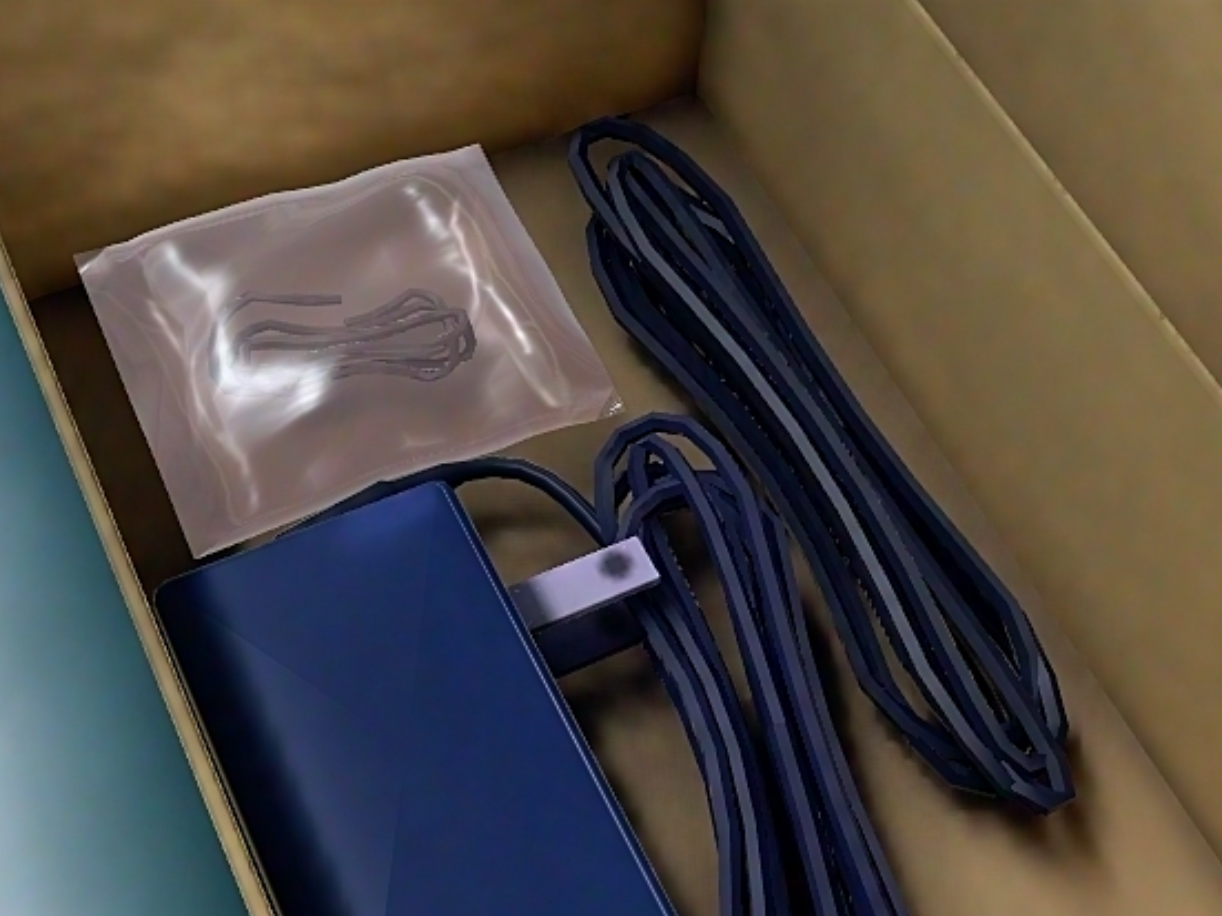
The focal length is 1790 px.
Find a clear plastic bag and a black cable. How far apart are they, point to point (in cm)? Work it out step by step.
Clear plastic bag: at (324, 375), depth ≈ 20.3 cm
Black cable: at (801, 446), depth ≈ 20.9 cm
Offset in the image plane ≈ 5.5 cm
Depth offset = 20.9 - 20.3 = 0.6 cm
Distance = √(offset in the image plane² + depth offset²) = √(5.5² + 0.6²) = 5.5 cm
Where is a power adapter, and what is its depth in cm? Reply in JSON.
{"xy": [442, 850], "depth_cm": 16.9}
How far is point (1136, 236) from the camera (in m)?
0.173
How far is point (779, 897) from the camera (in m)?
0.181
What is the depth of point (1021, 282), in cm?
19.6
